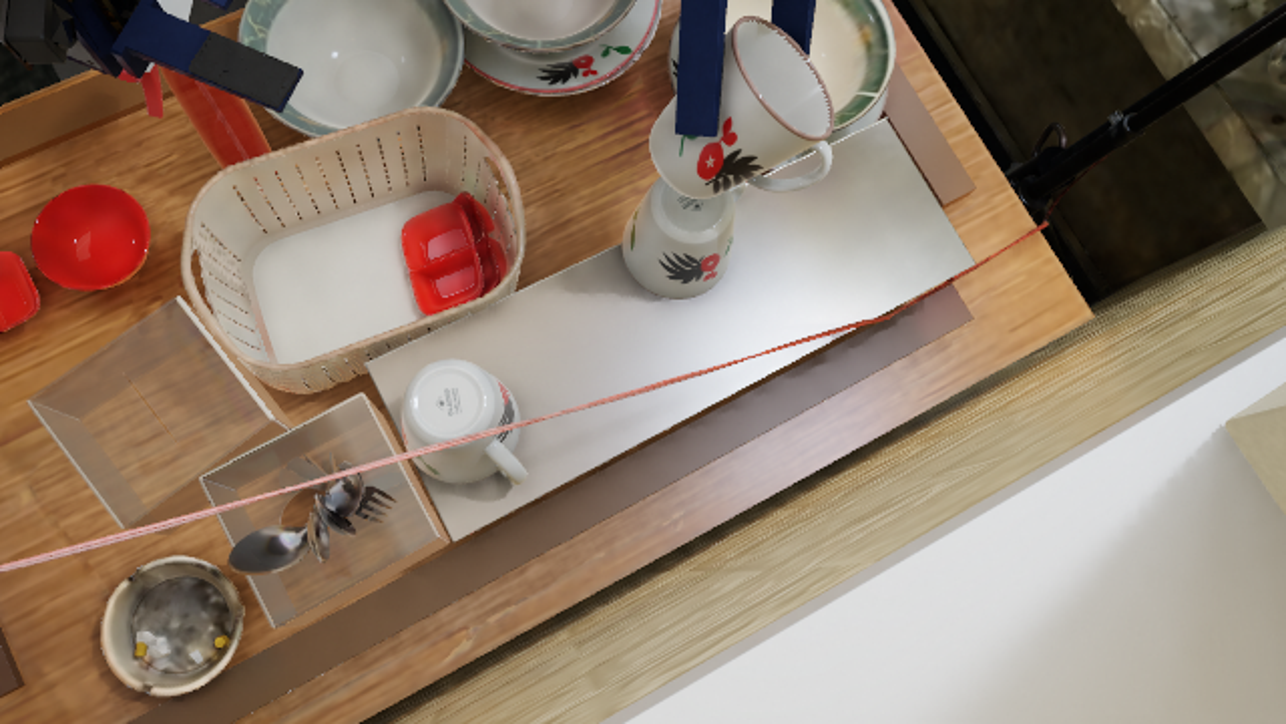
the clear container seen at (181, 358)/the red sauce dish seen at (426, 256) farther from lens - The red sauce dish
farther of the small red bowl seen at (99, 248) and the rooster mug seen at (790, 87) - The small red bowl
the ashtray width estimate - 99 millimetres
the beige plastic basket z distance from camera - 798 millimetres
